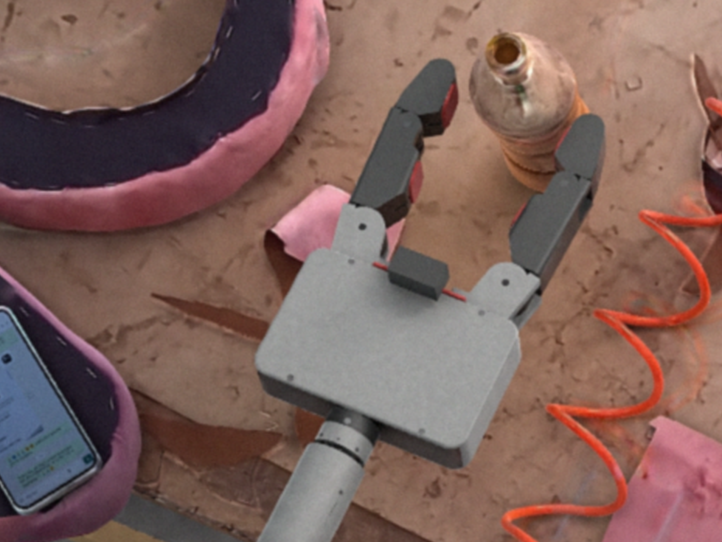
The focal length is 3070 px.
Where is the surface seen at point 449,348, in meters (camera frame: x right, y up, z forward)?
(0.066, -0.058, 2.297)

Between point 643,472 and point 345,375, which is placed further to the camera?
point 643,472

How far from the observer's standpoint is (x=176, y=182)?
252.9 centimetres

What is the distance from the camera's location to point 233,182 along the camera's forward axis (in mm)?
2567

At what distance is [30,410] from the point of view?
245.2cm

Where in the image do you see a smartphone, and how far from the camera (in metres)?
[22, 457], 2.439 metres

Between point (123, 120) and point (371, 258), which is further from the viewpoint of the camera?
point (123, 120)

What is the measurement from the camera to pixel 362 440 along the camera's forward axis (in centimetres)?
228.0

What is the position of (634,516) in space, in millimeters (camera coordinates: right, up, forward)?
(219, -196, 2455)

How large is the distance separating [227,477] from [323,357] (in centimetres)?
24.8

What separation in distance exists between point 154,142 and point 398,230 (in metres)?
0.217

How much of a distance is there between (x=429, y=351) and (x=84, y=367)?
326mm

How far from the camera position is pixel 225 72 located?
8.352ft

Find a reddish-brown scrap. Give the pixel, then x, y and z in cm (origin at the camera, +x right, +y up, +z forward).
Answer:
[202,449], at (-13.0, -14.7, 252.4)

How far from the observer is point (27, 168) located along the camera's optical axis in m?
2.539

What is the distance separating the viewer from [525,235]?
7.663 feet

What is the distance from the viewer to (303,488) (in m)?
2.258

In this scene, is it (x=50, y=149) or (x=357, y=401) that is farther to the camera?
(x=50, y=149)

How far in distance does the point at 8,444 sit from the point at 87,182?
0.234m
